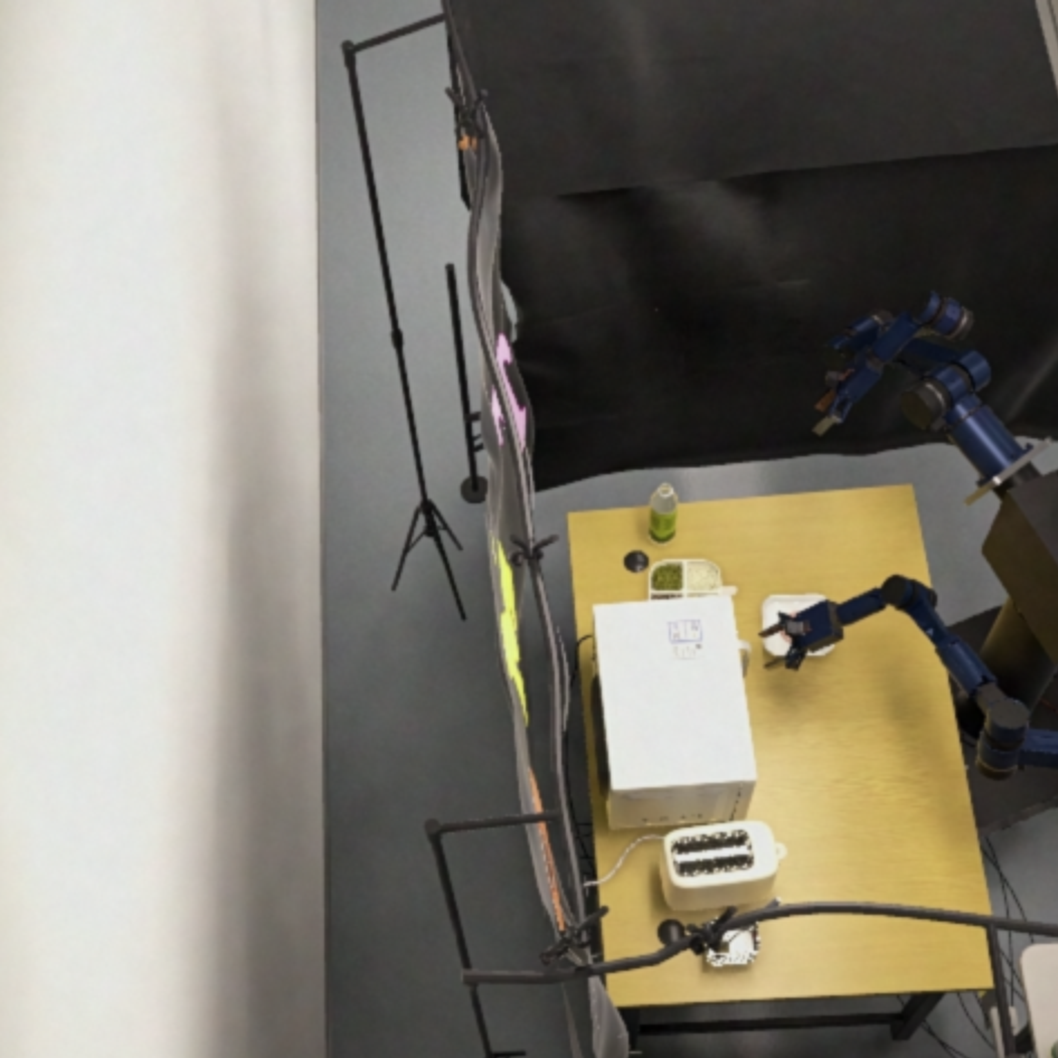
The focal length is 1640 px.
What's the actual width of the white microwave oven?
0.32 metres
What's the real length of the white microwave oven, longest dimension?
It measures roughly 0.48 metres.
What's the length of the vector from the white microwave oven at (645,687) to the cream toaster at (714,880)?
Close to 0.42 metres.
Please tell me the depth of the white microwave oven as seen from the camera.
It's 3.40 metres away.
